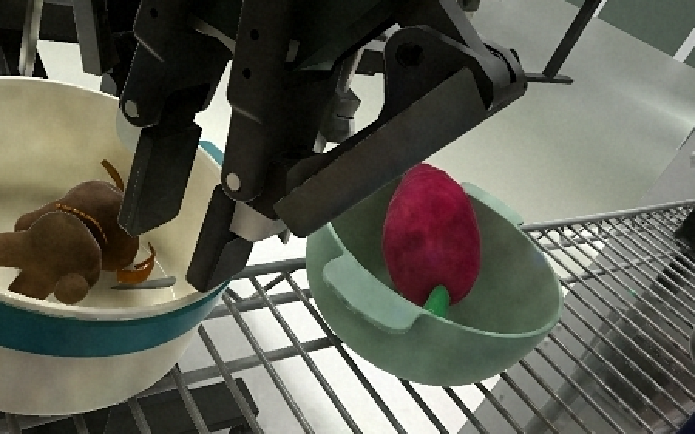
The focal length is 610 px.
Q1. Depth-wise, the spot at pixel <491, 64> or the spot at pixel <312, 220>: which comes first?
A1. spot at pixel <491, 64>

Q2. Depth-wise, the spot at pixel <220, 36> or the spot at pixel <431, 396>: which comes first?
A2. spot at pixel <220, 36>

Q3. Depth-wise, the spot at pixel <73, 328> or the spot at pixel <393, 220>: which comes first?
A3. spot at pixel <73, 328>

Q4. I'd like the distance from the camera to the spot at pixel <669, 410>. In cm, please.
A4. 79.6

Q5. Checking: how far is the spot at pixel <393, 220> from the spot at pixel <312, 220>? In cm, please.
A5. 14.7

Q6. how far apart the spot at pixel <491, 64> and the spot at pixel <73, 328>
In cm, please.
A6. 12.5

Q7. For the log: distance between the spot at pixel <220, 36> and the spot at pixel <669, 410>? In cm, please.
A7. 82.5

